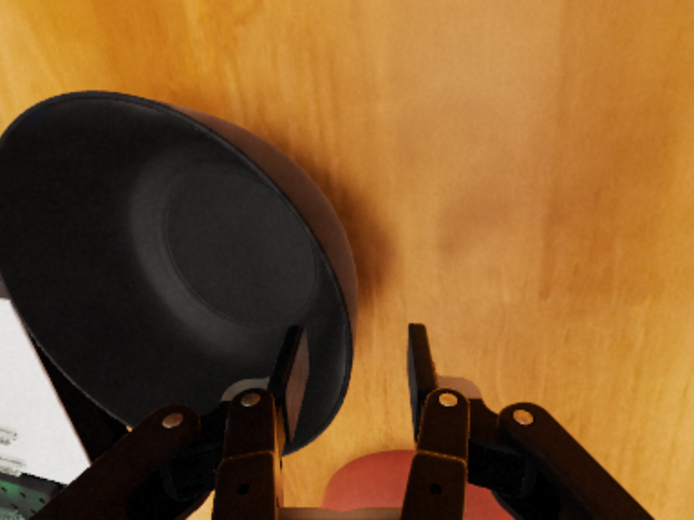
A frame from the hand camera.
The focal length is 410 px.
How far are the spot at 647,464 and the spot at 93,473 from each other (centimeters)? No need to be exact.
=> 24 cm
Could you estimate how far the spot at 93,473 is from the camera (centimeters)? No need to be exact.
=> 10 cm
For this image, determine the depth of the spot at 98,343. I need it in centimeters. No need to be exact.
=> 23 cm
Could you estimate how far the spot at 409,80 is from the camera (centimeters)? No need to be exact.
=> 16 cm
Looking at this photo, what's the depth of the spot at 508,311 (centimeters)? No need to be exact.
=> 19 cm
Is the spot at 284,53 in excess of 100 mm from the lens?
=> Yes
